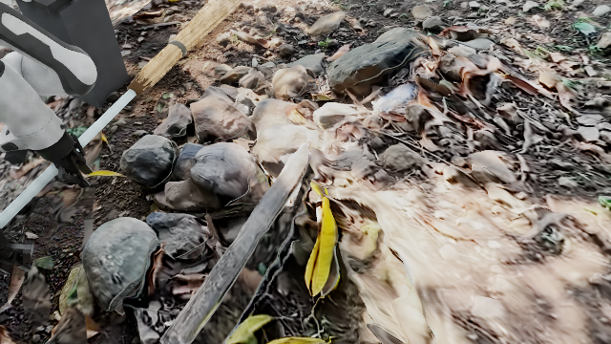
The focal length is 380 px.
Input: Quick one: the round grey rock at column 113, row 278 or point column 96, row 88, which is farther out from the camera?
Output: point column 96, row 88
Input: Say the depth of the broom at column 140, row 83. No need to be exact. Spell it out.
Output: one hundred fourteen centimetres
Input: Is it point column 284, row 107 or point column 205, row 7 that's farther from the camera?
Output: point column 205, row 7
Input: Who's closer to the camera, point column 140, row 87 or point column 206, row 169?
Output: point column 206, row 169
